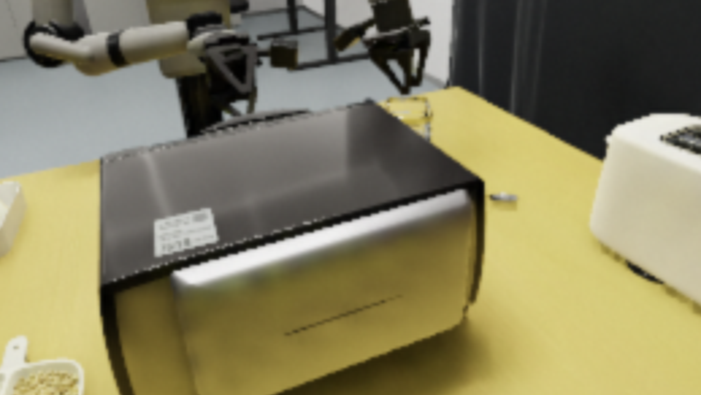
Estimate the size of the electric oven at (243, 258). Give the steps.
True size: about 34.9 cm
Edges: (100, 303), (484, 183)
Size in pixels = sqrt((484 - 100)^2 + (303 - 183)^2) = 402 px
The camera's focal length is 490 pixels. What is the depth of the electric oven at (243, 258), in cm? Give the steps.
Distance = focal length * true size / size in pixels = 490 * 34.9 / 402 = 42.5 cm
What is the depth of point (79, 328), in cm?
59.8
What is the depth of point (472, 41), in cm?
209.7
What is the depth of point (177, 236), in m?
0.414
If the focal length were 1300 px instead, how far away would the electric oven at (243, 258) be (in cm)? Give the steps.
Distance = focal length * true size / size in pixels = 1300 * 34.9 / 402 = 112.9 cm
